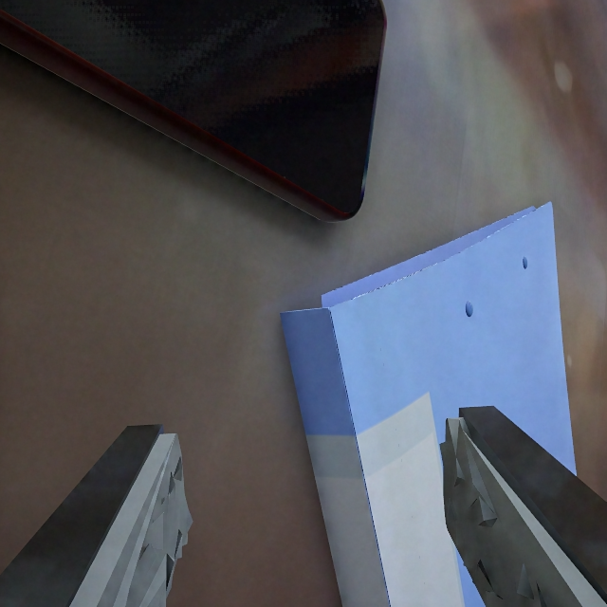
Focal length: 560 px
1. Compute the depth of the spot at pixel <137, 305> in camera coordinates. Give it in inches.
Roughly 5.6 inches.
2. Compute the depth of the spot at pixel <387, 44> in camera coordinates. Give it in inches.
Roughly 9.0 inches.
3. Compute the depth of the spot at pixel <395, 45> in camera coordinates. Give it in inches.
Roughly 9.2 inches.
